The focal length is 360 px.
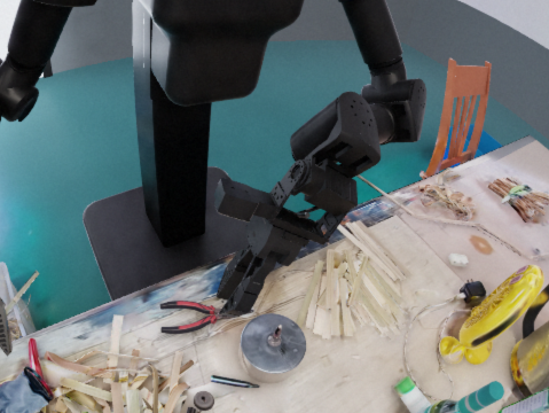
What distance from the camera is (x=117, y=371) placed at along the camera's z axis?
46.2 centimetres

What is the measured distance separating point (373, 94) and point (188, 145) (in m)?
0.458

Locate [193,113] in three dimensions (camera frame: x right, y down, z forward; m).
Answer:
(-0.192, -0.220, 0.808)

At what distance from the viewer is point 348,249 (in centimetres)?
74.6

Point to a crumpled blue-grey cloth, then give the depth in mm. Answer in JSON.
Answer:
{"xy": [31, 396], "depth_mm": 384}

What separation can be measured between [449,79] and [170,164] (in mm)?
1022

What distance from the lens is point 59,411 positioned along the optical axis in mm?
410

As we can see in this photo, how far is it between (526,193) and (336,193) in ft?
3.041

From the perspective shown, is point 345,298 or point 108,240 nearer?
point 345,298

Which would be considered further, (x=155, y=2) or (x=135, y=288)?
(x=135, y=288)

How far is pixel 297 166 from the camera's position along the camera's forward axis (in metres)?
0.460

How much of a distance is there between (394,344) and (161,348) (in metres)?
0.411

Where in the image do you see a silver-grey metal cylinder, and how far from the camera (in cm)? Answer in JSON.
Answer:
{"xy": [271, 361], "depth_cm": 48.6}

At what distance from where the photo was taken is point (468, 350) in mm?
586

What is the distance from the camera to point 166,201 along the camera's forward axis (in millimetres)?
948

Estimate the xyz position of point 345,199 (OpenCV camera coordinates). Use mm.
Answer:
(93, -10, 461)

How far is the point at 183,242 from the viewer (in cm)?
110.5

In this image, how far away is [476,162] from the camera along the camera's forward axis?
1145 millimetres
